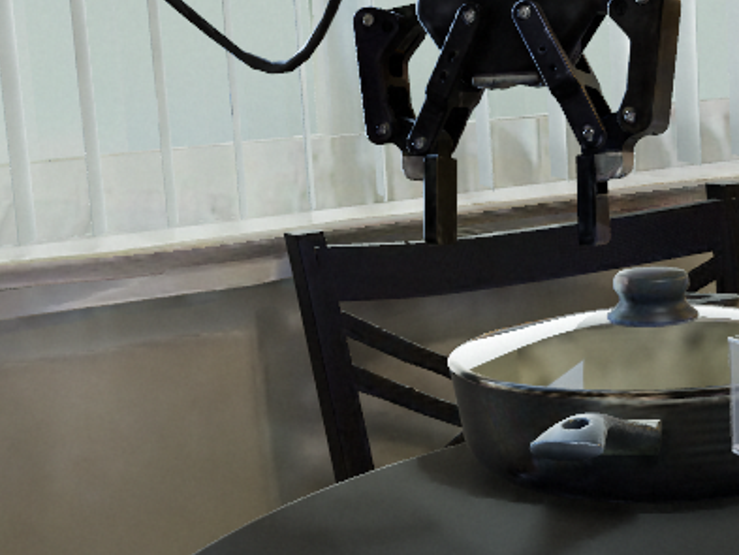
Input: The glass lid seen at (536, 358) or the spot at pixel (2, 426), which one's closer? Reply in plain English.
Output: Closer: the glass lid seen at (536, 358)
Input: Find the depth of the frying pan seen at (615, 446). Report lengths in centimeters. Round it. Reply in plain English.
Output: I'd estimate 83 centimeters.
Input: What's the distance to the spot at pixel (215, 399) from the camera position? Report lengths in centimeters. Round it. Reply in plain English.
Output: Its depth is about 131 centimeters.
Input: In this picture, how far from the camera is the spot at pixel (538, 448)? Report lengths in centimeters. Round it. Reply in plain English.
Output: The depth is 68 centimeters.
